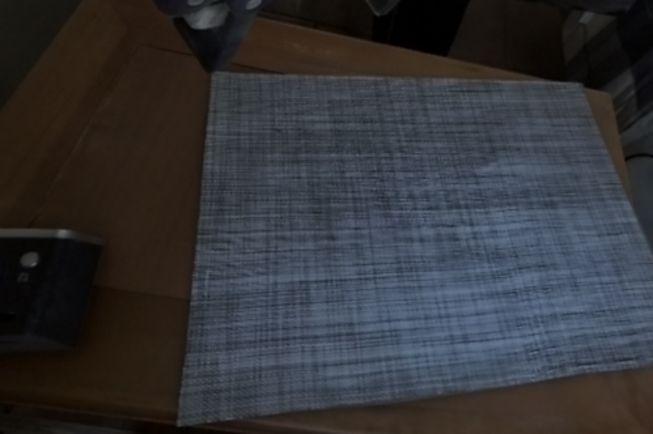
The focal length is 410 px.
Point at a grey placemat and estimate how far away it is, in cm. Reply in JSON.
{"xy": [356, 184], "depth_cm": 40.5}
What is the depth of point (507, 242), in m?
0.402
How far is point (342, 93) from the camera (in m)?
0.456
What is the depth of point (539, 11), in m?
1.645
